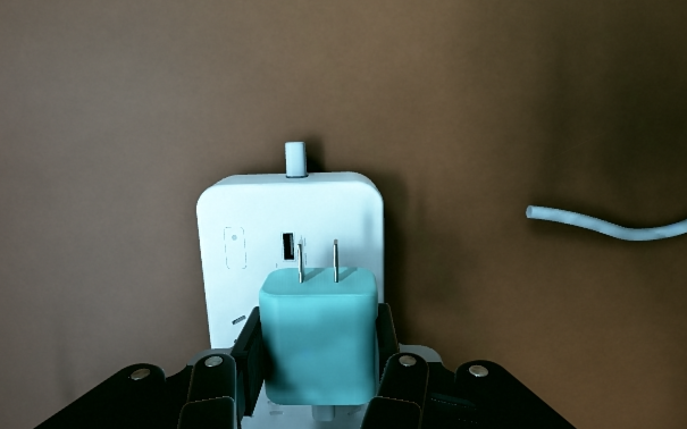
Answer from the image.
**Question:** I want to know how far the power strip cord at column 622, row 232 is from the camera. Tell me briefly.
**Answer:** 0.212 meters, roughly.

**Question:** I want to know how far the light teal phone charger at column 337, row 310 is from the camera. Tell me briefly.
**Answer:** 0.138 meters, roughly.

**Question:** I want to know how far the point at column 651, row 146 is from the camera. Tell me briefly.
**Answer:** 0.213 meters, roughly.

